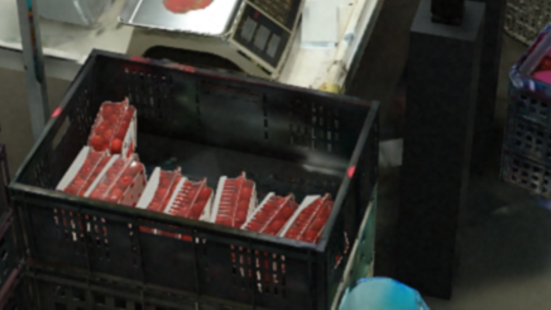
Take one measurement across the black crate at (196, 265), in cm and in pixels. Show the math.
Physical span ≈ 64.5 cm
Edges: (29, 152), (364, 215)
Span in pixels = √((364 - 29)² + (215 - 152)²) = 341 px
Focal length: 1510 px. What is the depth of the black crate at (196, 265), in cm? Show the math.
Depth = focal length · physical span / span in pixels = 1510 · 64.5 / 341 = 285.6 cm
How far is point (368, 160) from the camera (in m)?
2.957
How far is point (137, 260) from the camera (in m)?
2.789
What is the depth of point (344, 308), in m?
2.845
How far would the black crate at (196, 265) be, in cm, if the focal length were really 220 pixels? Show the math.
Depth = focal length · physical span / span in pixels = 220 · 64.5 / 341 = 41.6 cm
